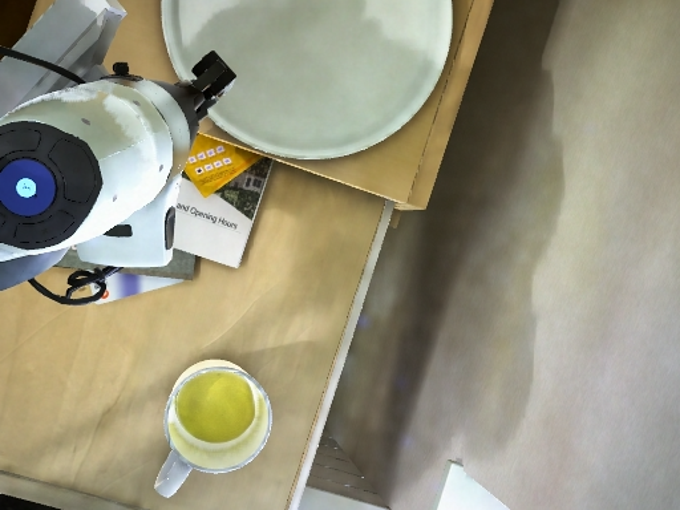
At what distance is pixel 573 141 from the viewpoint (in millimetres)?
923

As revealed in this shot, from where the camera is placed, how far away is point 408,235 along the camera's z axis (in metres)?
1.404

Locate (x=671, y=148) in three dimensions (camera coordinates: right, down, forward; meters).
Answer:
(0.240, -0.077, 0.734)

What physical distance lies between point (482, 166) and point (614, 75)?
0.995 feet

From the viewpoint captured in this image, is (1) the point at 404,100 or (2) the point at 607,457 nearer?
(2) the point at 607,457

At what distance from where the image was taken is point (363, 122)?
0.942m

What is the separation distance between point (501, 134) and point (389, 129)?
0.245 m

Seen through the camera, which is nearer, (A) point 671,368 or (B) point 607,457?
(A) point 671,368

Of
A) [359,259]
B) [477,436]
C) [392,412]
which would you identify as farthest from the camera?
[392,412]

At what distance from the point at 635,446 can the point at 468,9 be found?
47.7 centimetres

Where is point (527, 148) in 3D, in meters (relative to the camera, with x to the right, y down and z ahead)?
(0.192, -0.109, 1.037)

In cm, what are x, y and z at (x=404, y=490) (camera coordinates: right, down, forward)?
(6.8, 24.9, 107.4)

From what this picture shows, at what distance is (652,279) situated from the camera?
0.700m

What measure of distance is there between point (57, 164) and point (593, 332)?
0.423 metres

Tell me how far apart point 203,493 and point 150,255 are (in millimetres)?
358

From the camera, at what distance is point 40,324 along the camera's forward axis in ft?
3.087

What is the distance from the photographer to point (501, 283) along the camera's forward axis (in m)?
0.987

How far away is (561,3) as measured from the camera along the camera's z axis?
108.1 cm

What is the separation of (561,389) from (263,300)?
1.035ft

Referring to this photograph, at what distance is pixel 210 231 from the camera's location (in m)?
0.957

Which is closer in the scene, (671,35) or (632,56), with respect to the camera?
(671,35)

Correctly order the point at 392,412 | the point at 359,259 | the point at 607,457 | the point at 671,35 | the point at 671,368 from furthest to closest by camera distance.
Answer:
the point at 392,412
the point at 359,259
the point at 671,35
the point at 607,457
the point at 671,368

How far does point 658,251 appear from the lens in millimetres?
705
